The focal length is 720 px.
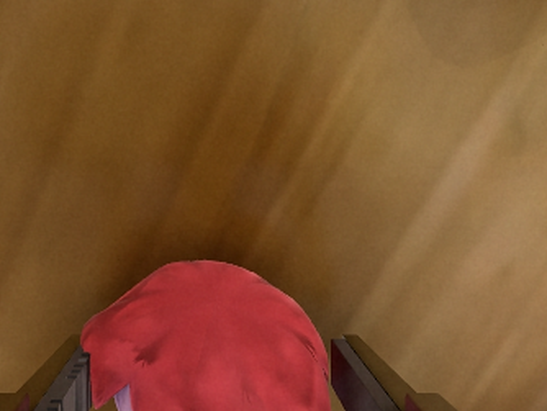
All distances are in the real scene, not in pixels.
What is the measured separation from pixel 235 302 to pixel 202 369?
0.062 ft

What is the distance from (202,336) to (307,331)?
2.6cm

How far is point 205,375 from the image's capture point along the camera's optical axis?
0.473 ft

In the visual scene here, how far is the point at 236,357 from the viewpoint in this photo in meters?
0.147

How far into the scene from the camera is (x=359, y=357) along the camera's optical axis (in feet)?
0.518

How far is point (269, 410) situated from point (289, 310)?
0.081 ft

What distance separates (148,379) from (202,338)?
14 mm

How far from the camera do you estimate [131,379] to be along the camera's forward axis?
14.9 cm

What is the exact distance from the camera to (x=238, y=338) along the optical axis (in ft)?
0.493

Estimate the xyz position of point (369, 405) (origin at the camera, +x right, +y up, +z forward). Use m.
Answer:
(0.017, -0.037, 0.135)

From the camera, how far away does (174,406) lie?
143 millimetres

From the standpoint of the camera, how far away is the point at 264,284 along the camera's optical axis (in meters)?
0.170

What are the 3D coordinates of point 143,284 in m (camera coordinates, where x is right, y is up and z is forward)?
(-0.031, -0.019, 0.169)

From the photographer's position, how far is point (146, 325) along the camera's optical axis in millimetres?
151

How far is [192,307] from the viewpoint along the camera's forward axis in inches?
6.09

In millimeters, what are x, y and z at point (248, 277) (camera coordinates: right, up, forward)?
(-6, -17, 169)
